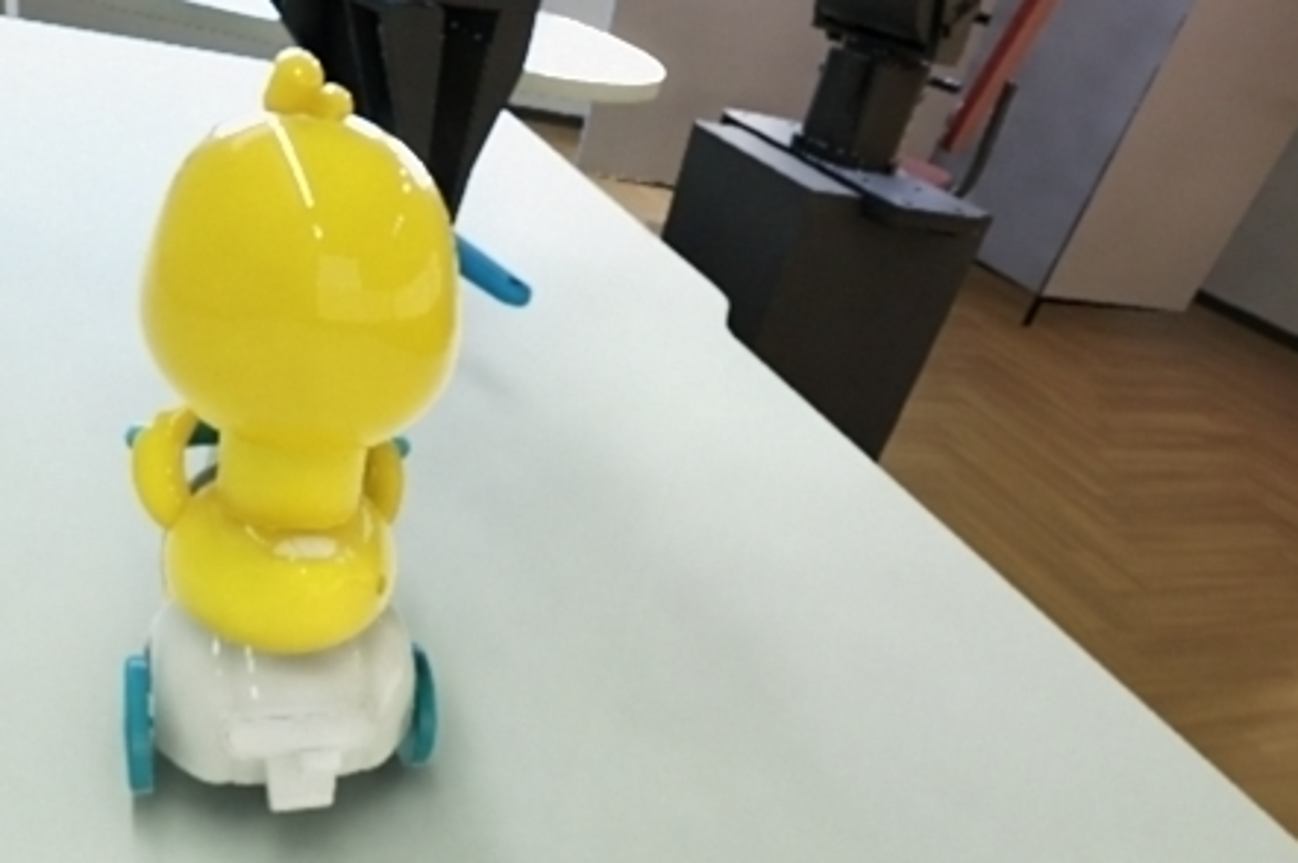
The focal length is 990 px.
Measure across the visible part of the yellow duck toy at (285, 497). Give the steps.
True size: about 11.6 cm
Edge pixels: (267, 798), (312, 59)
Size in pixels = sqrt((312 - 267)^2 + (798 - 59)^2) = 740 px
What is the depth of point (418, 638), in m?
0.24
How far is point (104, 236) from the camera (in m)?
0.40
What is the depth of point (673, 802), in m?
0.21
